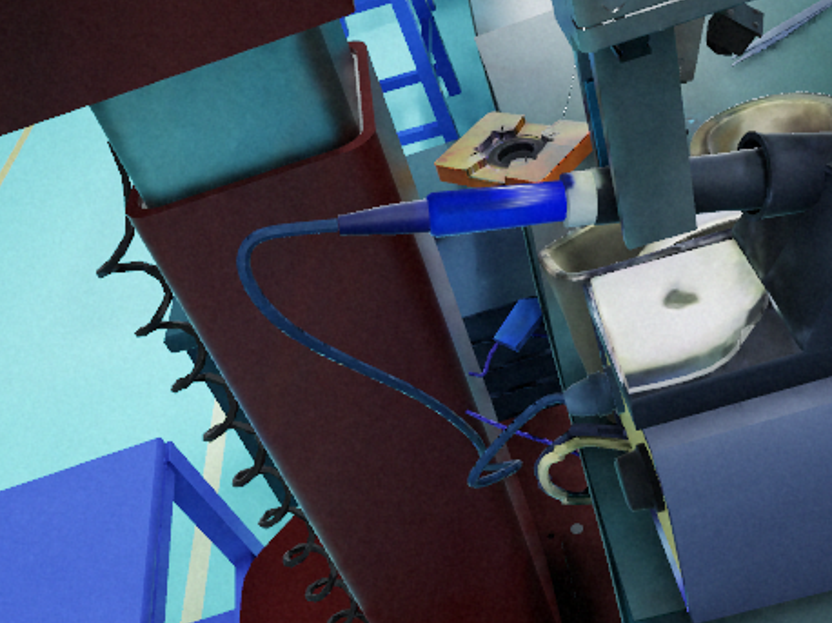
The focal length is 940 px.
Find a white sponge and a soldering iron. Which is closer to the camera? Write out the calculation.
White sponge: pixel (687, 315), depth ≈ 34.5 cm
Soldering iron: pixel (507, 204), depth ≈ 30.6 cm
Compare the depths: 30.6 < 34.5
Closer to the camera: soldering iron
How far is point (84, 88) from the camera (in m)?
0.371
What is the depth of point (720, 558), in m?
0.346
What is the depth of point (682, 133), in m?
0.280
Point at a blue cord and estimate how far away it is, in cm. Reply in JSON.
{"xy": [251, 284], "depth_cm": 31.4}
